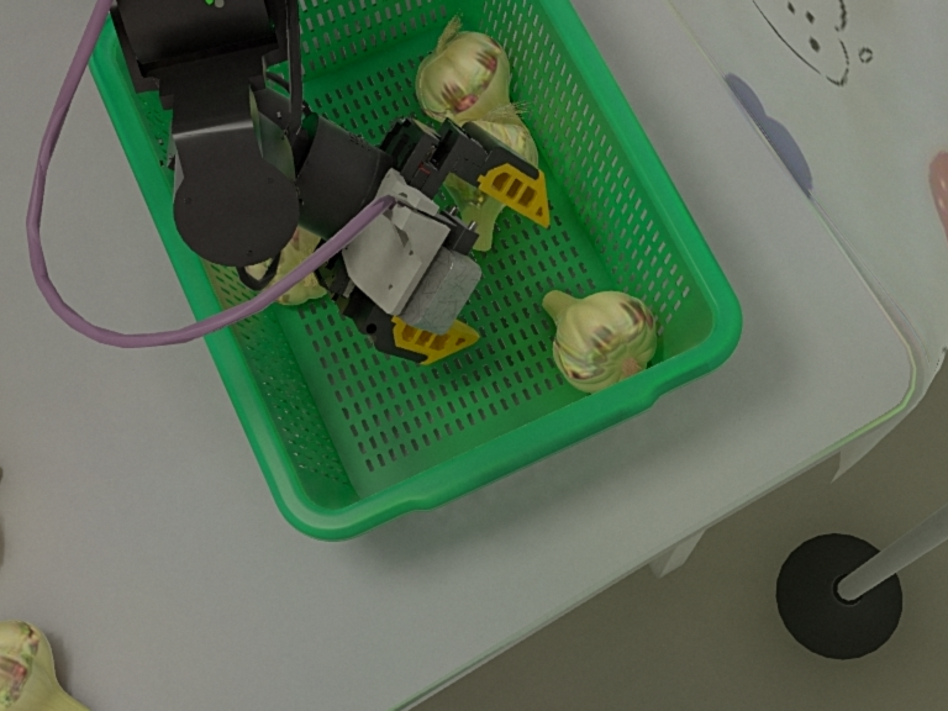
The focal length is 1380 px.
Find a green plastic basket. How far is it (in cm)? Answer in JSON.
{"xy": [491, 449], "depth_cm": 72.5}
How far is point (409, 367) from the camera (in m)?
0.849
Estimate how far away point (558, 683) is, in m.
1.520
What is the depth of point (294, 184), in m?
0.638
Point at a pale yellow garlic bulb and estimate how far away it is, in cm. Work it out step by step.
Pixel: (601, 326)
Endpoints: (553, 346), (655, 324)
Size in the image = √((655 − 553)² + (346 − 324)²) = 104 px
Physical size ≈ 6.1 cm
Distance from the camera = focal length × physical size / size in the image = 1380 × 6.1 / 104 = 80.9 cm
